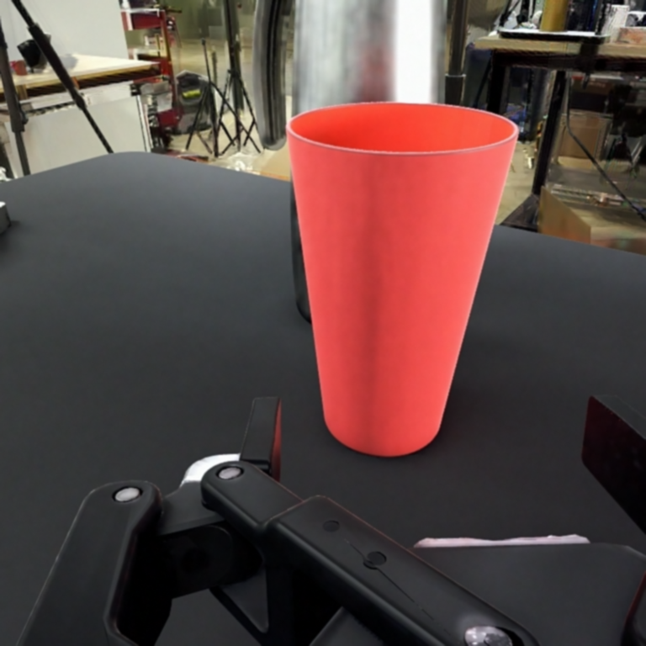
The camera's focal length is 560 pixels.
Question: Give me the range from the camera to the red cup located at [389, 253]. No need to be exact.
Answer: Looks like 0.20 m.

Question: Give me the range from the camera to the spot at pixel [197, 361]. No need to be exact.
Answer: Looks like 0.34 m.

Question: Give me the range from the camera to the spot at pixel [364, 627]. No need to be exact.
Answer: Looks like 0.08 m.

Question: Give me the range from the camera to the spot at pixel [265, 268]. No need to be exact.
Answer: Looks like 0.44 m.

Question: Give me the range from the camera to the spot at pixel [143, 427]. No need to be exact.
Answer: Looks like 0.29 m.

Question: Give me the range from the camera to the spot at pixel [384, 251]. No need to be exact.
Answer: Looks like 0.20 m.

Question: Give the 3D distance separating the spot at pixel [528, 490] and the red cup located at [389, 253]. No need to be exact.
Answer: It comes to 0.13 m.

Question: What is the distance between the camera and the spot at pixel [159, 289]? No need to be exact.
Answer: Roughly 0.42 m from the viewpoint.

